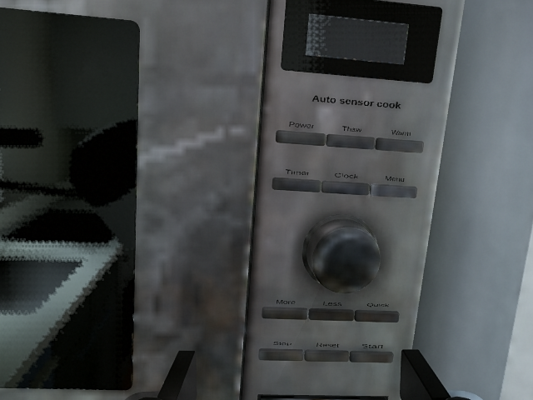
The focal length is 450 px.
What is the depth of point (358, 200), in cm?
20.7
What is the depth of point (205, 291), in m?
0.21
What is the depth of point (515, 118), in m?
0.22
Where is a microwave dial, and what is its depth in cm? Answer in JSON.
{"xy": [346, 250], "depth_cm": 19.7}
